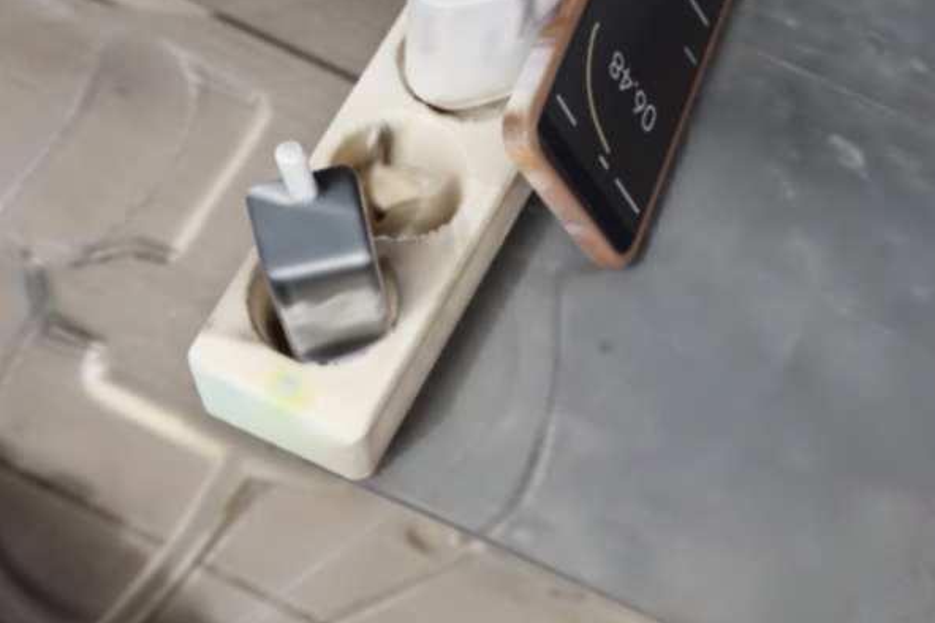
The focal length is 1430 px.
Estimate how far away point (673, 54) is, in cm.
46.0
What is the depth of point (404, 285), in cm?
40.4
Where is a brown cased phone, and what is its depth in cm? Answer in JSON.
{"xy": [603, 57], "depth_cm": 42.6}
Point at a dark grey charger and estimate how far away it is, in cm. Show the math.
Location: (325, 274)
Endpoints: (261, 264), (371, 238)
Apparent size = sqrt((371 - 261)^2 + (264 - 238)^2) = 113 px
Real size ≈ 2.8 cm
Depth = focal length * real size / apparent size = 1430 * 2.8 / 113 = 35.4 cm
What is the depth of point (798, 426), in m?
0.440
